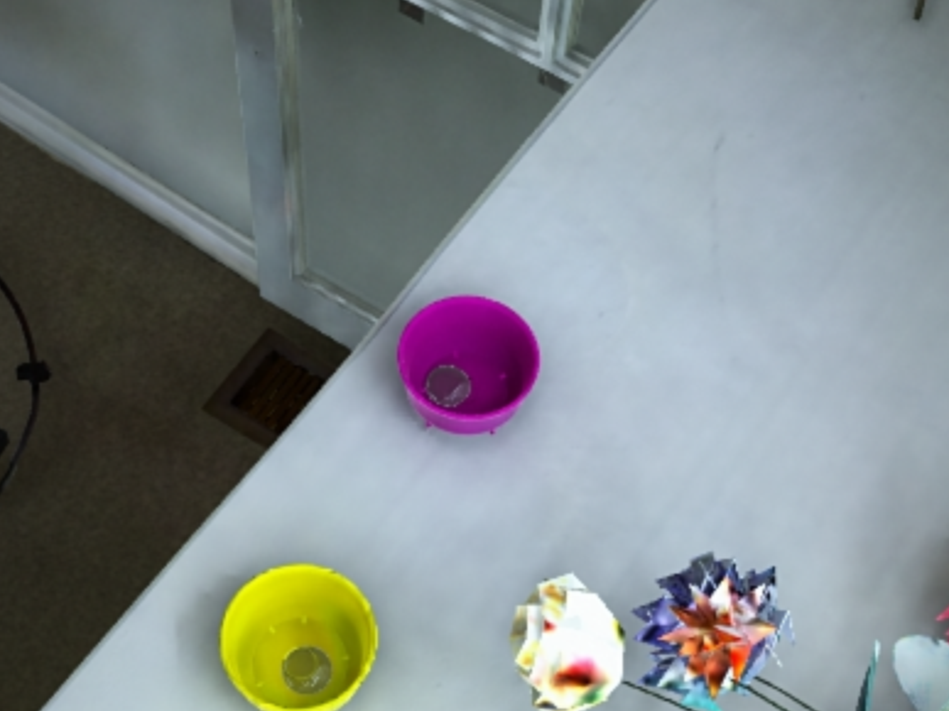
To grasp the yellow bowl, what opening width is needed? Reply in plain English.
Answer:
Width-wise, the yellow bowl comes in at 6.0 cm.
